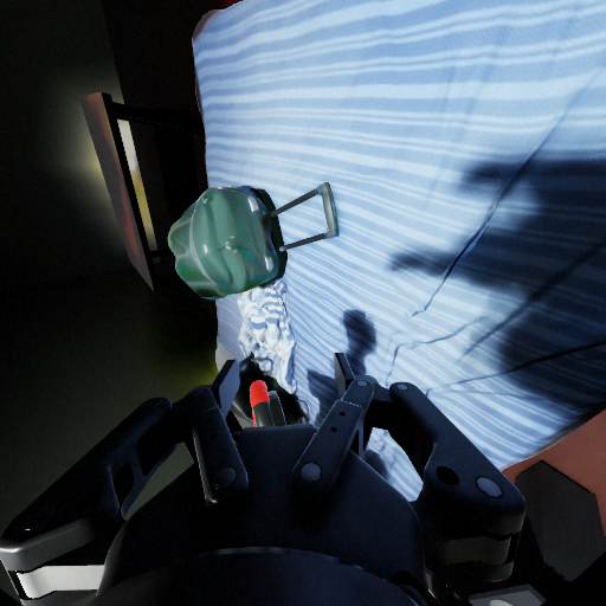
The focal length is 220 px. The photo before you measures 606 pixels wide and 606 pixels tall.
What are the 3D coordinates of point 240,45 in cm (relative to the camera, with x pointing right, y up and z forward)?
(-15.8, 65.4, 55.4)

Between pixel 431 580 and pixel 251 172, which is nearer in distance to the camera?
pixel 431 580

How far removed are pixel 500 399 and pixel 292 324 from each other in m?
0.55

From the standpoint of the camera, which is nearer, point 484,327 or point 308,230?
point 484,327

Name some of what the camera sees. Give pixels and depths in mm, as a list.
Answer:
- green trolley bag [226, 225]: 573 mm

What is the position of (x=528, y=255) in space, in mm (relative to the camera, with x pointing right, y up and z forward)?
(325, 69, 314)

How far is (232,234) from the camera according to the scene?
579 millimetres

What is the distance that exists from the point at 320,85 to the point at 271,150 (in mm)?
190

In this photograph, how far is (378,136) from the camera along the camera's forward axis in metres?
0.40

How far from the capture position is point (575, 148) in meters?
0.26

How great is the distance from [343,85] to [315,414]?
3.109ft

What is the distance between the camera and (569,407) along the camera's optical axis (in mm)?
346

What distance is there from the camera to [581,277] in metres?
0.29

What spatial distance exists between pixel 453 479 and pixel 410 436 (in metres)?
0.04

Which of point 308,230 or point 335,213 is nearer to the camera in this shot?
point 335,213

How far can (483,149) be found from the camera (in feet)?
1.03

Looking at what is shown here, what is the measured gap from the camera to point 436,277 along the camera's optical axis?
0.40 meters

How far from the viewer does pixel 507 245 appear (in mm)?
331
